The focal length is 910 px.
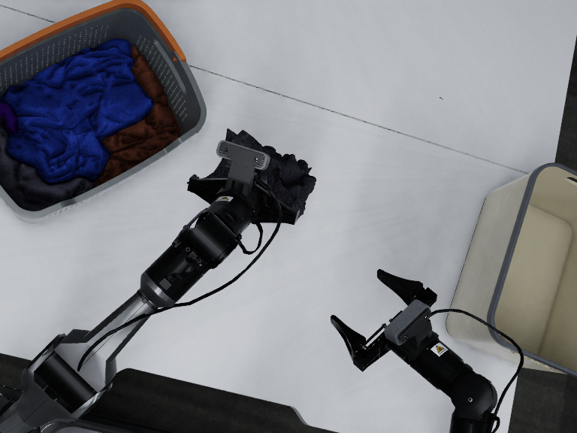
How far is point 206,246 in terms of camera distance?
3.755ft

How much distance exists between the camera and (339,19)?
183.9cm

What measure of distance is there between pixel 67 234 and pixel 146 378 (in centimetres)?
83.2

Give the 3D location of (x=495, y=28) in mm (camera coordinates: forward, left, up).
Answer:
(1937, -437, 396)

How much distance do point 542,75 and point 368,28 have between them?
1.307 ft

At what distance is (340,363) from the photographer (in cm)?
173.9

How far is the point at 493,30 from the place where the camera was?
6.348 feet

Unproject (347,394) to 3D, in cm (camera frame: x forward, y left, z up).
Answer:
(173.4, -11.2, -33.6)

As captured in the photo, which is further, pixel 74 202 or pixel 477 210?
pixel 477 210

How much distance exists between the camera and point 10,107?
62.54 inches

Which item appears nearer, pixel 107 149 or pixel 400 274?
pixel 107 149

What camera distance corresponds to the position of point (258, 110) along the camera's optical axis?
176.5 centimetres

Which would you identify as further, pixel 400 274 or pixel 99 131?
pixel 400 274

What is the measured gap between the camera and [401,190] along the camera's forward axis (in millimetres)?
1825

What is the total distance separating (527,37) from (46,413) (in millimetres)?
1300

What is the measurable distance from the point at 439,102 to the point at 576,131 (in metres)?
1.122

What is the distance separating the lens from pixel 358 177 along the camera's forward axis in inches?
70.98
